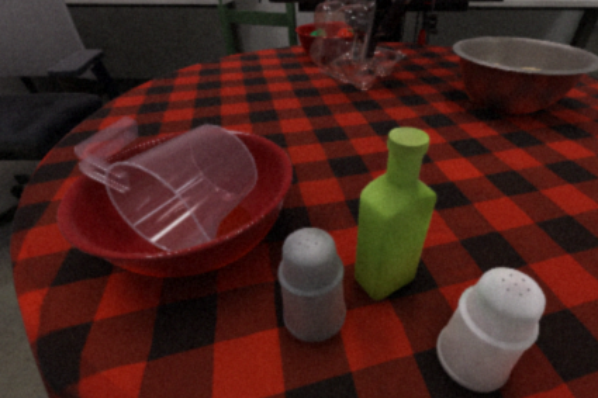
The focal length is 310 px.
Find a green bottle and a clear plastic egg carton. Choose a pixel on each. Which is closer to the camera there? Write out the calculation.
Green bottle: at (393, 258), depth ≈ 19.6 cm
Clear plastic egg carton: at (334, 59), depth ≈ 45.9 cm
Compare the depths: 19.6 < 45.9
Closer to the camera: green bottle
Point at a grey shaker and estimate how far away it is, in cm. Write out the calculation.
Location: (318, 318)
Edges: (281, 286), (341, 282)
Span in pixels = √((341 - 281)² + (286 - 282)²) = 60 px
Actual span ≈ 3.4 cm
Depth = focal length × actual span / span in pixels = 310 × 3.4 / 60 = 17.6 cm
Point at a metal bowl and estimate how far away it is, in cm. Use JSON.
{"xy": [511, 90], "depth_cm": 42.0}
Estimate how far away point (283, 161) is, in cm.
26.1
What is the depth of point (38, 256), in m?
0.25
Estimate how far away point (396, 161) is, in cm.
16.3
